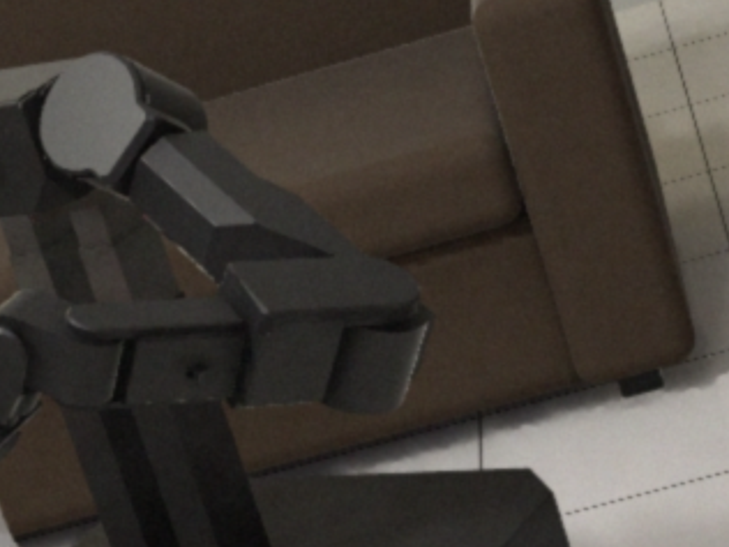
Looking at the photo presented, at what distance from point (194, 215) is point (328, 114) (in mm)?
1548

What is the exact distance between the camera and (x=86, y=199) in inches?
108.97

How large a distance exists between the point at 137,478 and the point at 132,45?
57.53 inches

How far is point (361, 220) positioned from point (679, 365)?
20.52 inches

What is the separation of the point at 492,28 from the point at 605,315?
1.383 ft

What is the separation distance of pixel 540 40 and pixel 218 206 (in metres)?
1.232

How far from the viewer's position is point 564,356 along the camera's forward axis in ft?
12.489

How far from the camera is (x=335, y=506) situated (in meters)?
3.166

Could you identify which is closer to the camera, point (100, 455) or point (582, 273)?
point (100, 455)

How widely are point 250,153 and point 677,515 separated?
874 mm

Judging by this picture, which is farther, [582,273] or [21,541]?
[21,541]

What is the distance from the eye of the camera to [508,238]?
375.6 cm

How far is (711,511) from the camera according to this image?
3.443 m

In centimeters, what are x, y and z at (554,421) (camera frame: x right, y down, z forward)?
(26.1, 20.2, 385.9)

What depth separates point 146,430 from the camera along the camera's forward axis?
289.1 cm

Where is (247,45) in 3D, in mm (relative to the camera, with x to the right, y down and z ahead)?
(-178, -349, 4295)

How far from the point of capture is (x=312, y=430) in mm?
3852

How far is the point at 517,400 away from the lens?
12.622ft

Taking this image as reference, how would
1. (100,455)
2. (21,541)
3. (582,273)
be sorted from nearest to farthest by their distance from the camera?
(100,455) → (582,273) → (21,541)

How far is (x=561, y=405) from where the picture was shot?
12.815 feet

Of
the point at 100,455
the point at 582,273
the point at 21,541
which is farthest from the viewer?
the point at 21,541

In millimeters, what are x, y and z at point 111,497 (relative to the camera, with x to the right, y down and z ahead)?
(-266, 236, 2958)
